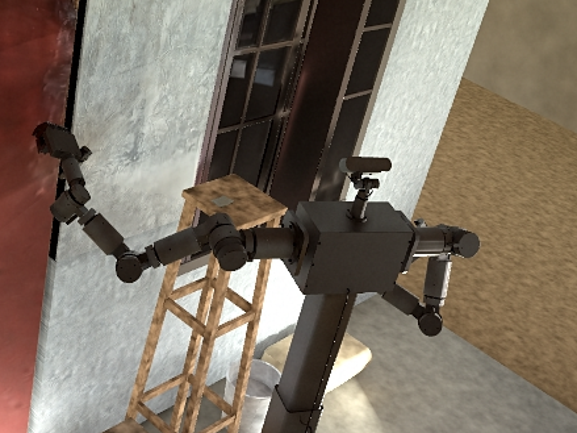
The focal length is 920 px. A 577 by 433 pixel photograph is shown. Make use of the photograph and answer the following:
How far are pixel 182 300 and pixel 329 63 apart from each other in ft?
4.009

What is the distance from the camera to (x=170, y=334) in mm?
4114

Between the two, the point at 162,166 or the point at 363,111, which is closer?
the point at 162,166

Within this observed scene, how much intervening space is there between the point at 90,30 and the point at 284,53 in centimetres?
105.5

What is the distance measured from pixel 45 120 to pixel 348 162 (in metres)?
1.025

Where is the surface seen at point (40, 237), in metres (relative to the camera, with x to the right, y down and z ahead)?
(-0.873, 0.074, 3.206)

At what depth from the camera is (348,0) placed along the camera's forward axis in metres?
3.875

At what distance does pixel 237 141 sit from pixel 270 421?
118.5 cm

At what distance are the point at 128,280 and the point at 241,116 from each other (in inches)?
49.91

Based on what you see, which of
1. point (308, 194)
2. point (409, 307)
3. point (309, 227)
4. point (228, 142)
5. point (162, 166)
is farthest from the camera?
point (308, 194)

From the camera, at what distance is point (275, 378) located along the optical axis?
4.437 metres

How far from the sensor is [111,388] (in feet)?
12.999

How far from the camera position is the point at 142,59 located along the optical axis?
310.6 cm

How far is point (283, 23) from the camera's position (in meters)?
3.618

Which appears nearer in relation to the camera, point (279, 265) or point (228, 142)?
point (228, 142)

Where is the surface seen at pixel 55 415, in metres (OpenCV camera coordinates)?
(-0.958, 0.817, 3.744)

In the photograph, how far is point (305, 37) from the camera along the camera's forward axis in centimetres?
376.5

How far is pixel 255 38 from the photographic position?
139.12 inches

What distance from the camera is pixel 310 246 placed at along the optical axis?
2.696 metres

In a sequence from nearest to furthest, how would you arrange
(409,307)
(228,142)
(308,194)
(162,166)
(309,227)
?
(309,227)
(409,307)
(162,166)
(228,142)
(308,194)

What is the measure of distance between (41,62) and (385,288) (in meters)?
1.289

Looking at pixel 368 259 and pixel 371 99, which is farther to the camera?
pixel 371 99

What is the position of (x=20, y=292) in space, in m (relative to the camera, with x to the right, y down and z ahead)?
(-0.975, 0.277, 3.314)
